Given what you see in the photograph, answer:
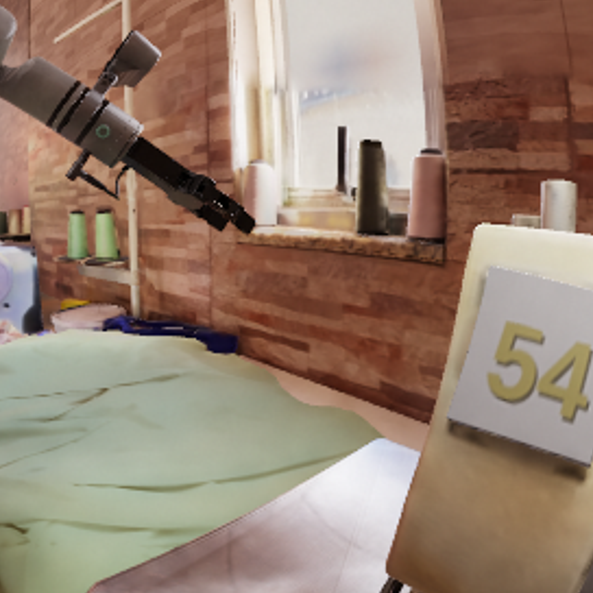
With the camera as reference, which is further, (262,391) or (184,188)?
(262,391)

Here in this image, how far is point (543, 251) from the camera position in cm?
9.5

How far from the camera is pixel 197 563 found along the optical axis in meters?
0.183

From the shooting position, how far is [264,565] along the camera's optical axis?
18.6cm

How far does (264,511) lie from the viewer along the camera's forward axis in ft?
0.732

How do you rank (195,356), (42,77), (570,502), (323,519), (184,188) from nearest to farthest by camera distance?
(570,502), (323,519), (42,77), (184,188), (195,356)

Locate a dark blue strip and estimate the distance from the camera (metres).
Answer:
(223, 341), 0.782 metres

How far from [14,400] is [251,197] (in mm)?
458

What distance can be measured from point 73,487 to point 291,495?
182 mm

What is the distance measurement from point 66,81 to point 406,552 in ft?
1.511

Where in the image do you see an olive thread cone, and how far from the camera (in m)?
[376,192], 0.622 m

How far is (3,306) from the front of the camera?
30.96 inches

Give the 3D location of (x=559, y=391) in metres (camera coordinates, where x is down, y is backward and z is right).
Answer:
(0.016, -0.083, 0.050)

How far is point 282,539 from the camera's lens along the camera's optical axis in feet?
0.669

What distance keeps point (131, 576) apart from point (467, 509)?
14.2 centimetres

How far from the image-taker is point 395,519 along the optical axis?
22.2 cm

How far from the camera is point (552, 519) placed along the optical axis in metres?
0.082

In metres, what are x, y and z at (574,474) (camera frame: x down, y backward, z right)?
(0.031, -0.081, 0.056)

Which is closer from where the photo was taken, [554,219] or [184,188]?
[554,219]
